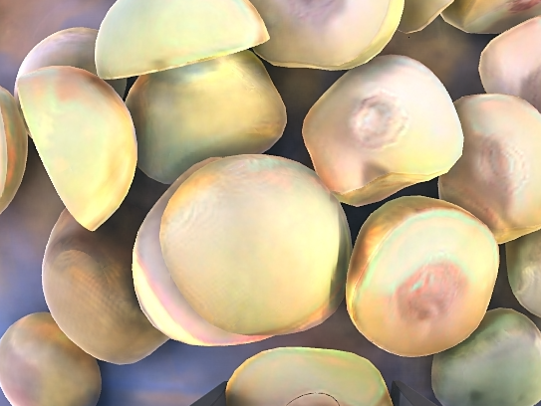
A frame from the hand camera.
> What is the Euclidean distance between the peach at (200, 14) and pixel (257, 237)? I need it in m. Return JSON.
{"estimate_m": 0.070}
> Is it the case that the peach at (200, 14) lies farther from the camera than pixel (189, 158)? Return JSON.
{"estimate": false}
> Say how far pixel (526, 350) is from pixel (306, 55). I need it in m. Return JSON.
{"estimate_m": 0.145}
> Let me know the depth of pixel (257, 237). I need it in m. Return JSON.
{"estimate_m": 0.110}
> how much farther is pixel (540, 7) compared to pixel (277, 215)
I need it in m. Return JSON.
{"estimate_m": 0.027}
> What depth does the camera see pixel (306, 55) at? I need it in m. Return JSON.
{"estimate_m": 0.139}
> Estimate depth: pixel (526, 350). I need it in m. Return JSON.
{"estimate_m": 0.128}
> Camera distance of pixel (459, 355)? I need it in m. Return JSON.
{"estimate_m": 0.138}
